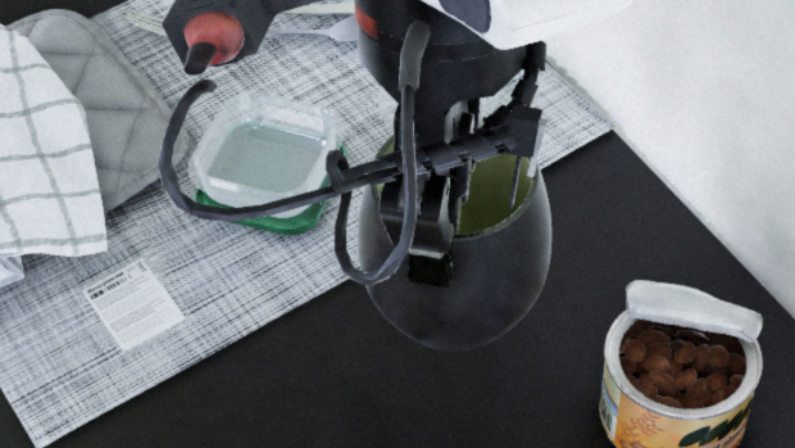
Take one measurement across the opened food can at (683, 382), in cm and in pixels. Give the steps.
True size ~ 8.2 cm
Edge pixels: (605, 360), (751, 402)
Size in pixels = sqrt((751 - 605)**2 + (402 - 360)**2) = 152 px
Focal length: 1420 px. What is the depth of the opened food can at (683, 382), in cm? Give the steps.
Depth = focal length * true size / size in pixels = 1420 * 8.2 / 152 = 76.6 cm
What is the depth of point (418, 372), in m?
0.870
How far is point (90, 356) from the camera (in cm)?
89.3
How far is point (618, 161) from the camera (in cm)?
96.2
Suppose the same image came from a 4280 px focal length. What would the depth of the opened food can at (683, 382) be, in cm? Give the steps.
Depth = focal length * true size / size in pixels = 4280 * 8.2 / 152 = 230.9 cm
